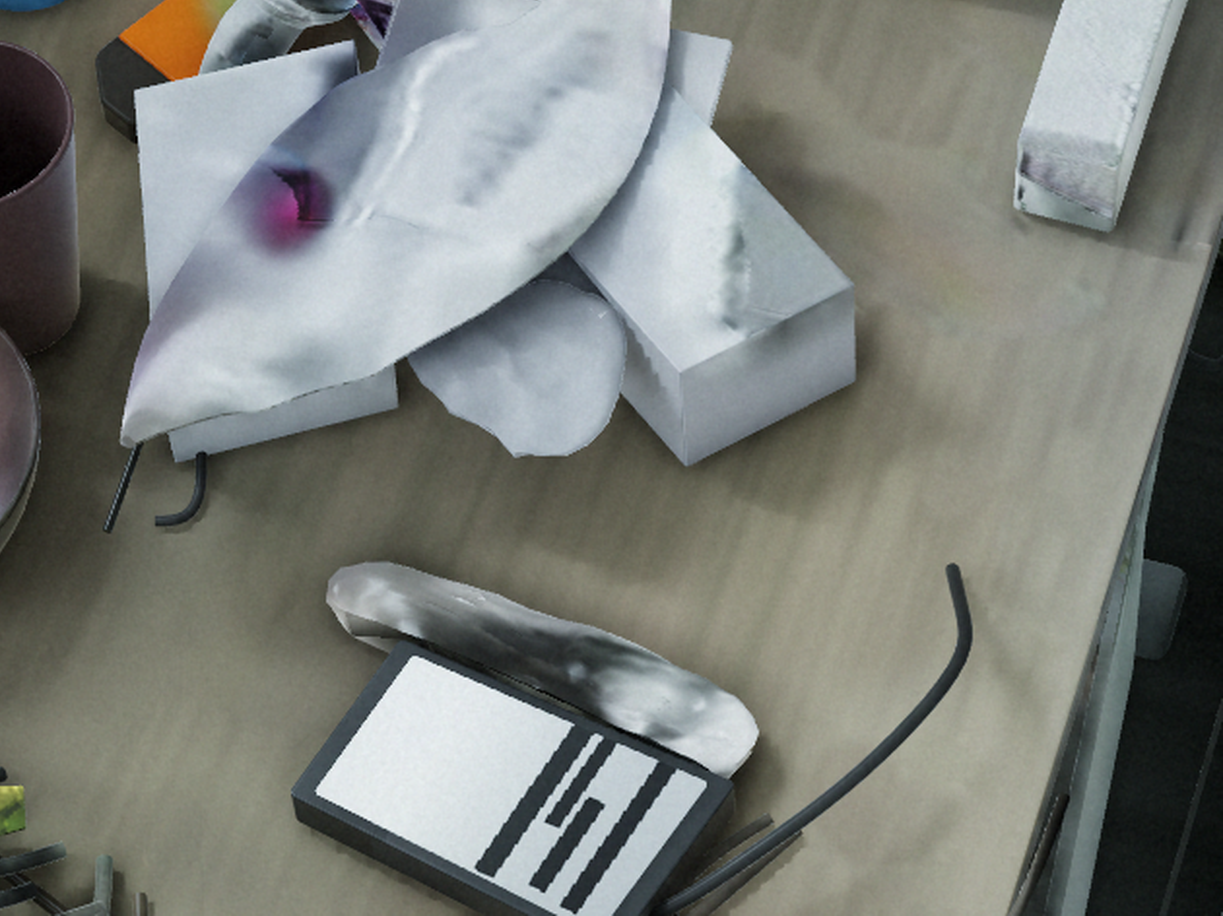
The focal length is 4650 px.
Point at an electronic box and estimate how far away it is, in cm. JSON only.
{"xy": [585, 841], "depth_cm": 186.9}
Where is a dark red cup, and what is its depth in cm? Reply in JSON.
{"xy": [4, 152], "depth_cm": 202.5}
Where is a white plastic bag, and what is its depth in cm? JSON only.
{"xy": [309, 253], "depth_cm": 196.4}
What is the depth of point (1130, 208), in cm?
204.8
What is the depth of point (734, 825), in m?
1.89
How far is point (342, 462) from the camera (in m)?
2.00
